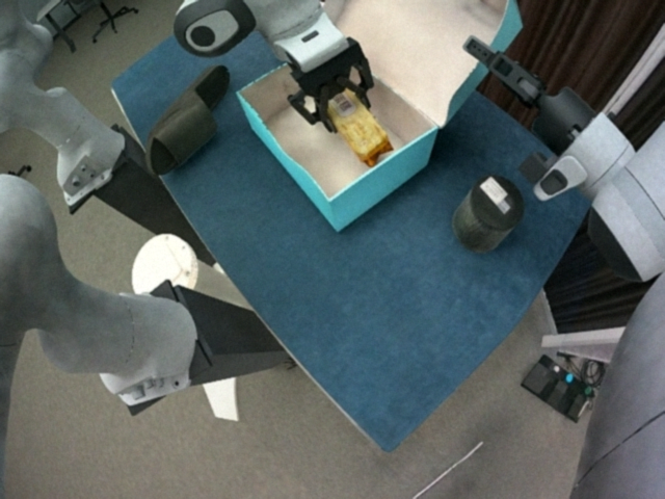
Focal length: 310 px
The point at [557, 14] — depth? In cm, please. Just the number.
39.9
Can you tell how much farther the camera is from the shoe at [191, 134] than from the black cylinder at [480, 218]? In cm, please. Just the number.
13.6
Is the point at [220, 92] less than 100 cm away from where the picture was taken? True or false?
True.
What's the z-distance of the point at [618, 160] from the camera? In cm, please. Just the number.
20.8
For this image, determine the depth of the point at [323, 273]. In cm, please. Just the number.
47.4
